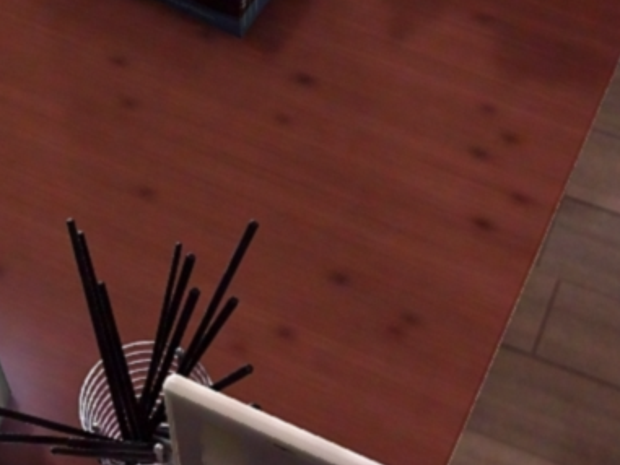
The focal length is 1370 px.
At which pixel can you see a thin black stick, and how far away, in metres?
(246,243), 0.804 metres

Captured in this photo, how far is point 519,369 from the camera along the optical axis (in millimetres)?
1879

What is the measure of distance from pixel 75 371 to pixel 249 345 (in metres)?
0.136

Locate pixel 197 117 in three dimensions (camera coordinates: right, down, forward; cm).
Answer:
(-9.6, -9.8, 117.2)

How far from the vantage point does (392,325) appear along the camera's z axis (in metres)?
1.080

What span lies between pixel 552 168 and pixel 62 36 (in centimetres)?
44.2

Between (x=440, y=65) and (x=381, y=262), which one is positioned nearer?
(x=381, y=262)

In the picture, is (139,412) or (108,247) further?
(108,247)

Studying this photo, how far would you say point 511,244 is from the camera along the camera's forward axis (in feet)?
3.675

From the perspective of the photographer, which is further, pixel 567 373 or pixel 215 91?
pixel 567 373

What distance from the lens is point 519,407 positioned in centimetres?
185.2

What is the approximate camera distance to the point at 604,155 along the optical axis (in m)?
2.056

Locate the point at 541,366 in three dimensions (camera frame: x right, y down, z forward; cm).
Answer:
(31.3, 18.2, 188.3)

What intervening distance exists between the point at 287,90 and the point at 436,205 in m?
0.169

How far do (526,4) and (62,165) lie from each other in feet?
1.444

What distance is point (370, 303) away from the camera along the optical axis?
1.090 metres

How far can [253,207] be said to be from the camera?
1.130 metres

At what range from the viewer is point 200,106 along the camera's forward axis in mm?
1178
